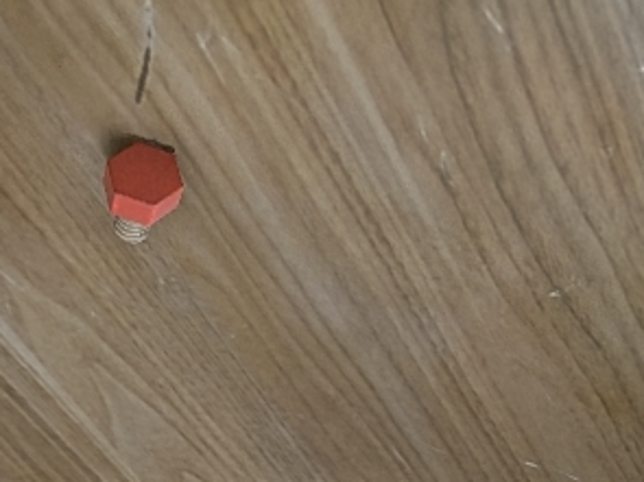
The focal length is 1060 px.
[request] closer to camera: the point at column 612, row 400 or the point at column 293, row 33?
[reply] That would be the point at column 293, row 33.
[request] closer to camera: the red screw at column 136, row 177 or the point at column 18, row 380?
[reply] That would be the red screw at column 136, row 177.
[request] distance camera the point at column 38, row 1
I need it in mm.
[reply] That's 314mm.
